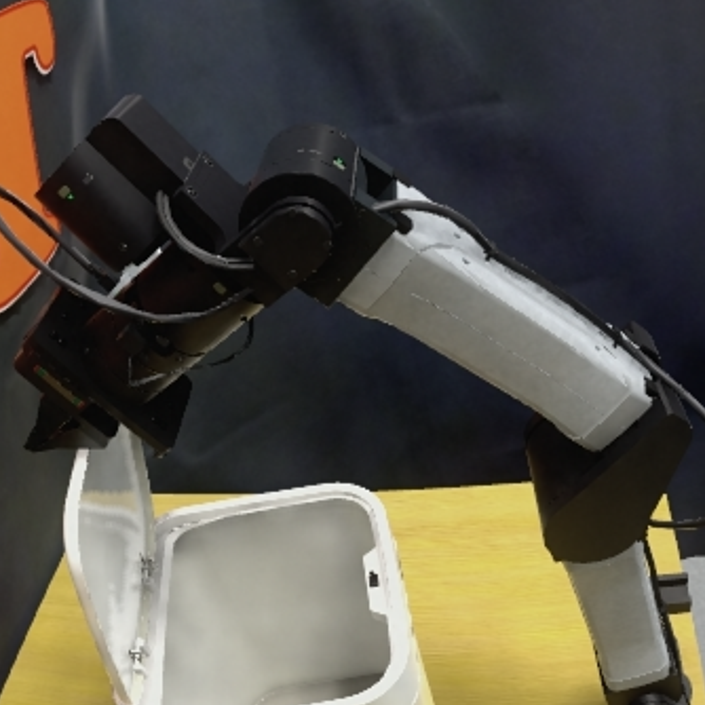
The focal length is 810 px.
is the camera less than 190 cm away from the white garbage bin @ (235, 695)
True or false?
true
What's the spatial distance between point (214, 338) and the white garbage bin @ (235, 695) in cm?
In the real scene, point (214, 338) and the white garbage bin @ (235, 695) are separated by 52.2 cm, point to point.
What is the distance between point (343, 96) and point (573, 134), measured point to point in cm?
The 3D distance between point (343, 96) and point (573, 134) comes to 34.2 cm.
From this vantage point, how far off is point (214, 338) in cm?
The depth of point (214, 338) is 42.1 cm.
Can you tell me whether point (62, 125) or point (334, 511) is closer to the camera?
Between point (62, 125) and point (334, 511), the one that comes first in depth is point (334, 511).
